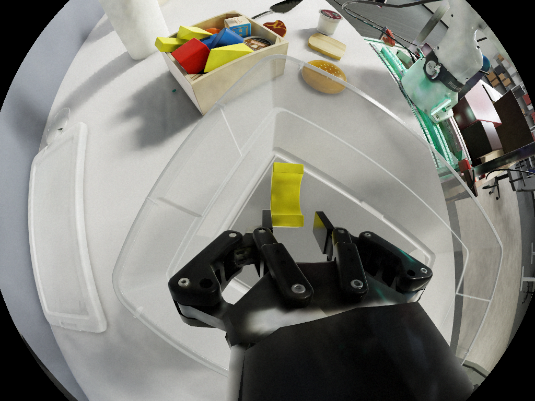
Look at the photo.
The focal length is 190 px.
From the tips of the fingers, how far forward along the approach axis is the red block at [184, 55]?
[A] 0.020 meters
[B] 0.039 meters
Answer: [B]
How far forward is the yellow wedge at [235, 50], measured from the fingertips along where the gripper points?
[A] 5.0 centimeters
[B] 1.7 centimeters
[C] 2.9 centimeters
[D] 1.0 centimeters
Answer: [A]
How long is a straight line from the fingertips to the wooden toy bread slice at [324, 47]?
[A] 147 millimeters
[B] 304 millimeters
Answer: [B]
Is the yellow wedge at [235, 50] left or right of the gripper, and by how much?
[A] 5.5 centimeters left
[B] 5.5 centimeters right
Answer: [A]
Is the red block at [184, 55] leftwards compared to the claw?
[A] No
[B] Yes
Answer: [B]
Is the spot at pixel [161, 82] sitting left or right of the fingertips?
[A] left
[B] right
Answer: [A]
